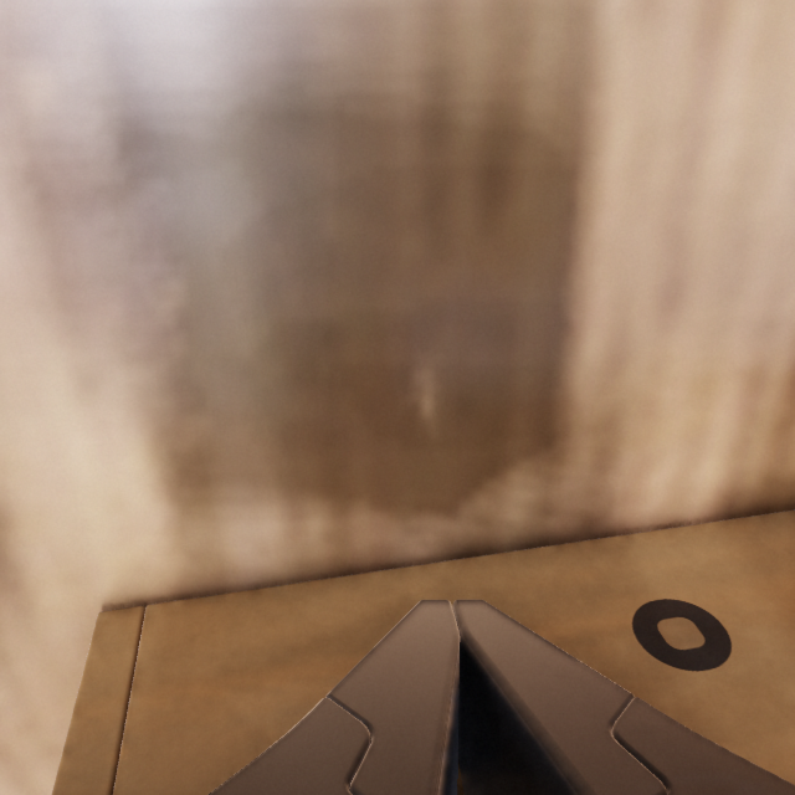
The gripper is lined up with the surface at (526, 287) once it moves 12mm to the right and 47mm up.
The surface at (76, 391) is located 61mm from the end effector's fingertips.
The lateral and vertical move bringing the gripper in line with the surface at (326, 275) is 17mm to the left and 48mm up.
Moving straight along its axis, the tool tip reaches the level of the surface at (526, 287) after 15mm.
